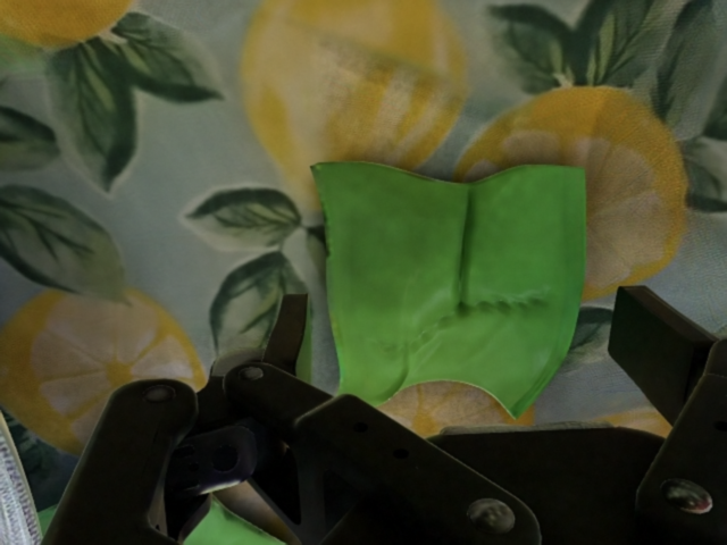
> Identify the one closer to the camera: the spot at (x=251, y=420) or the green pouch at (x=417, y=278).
The spot at (x=251, y=420)
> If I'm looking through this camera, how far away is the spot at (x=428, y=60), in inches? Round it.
About 7 in
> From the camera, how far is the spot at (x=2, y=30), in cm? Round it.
About 17 cm
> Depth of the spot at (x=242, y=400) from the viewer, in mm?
About 106 mm
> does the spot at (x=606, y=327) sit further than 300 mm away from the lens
No
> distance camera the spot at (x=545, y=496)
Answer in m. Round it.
About 0.08 m
